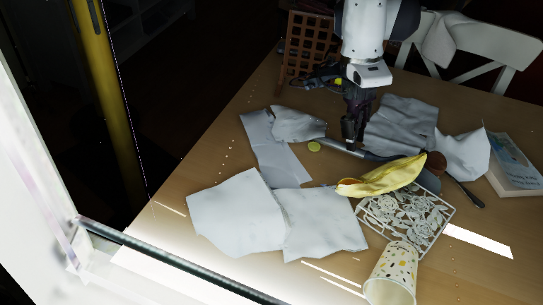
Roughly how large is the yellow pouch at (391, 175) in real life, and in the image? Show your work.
Physical size ≈ 18.8 cm
Endpoints: (339, 194), (423, 164)
Apparent size = sqrt((423 - 339)^2 + (194 - 164)^2) = 89 px
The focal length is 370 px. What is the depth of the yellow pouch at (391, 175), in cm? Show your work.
Distance from the camera = focal length * physical size / apparent size = 370 * 18.8 / 89 = 78.2 cm
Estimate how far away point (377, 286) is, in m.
0.685
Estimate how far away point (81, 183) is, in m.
1.735
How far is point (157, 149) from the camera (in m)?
1.927
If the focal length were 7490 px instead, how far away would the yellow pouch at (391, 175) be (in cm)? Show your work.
Distance from the camera = focal length * physical size / apparent size = 7490 * 18.8 / 89 = 1582.2 cm
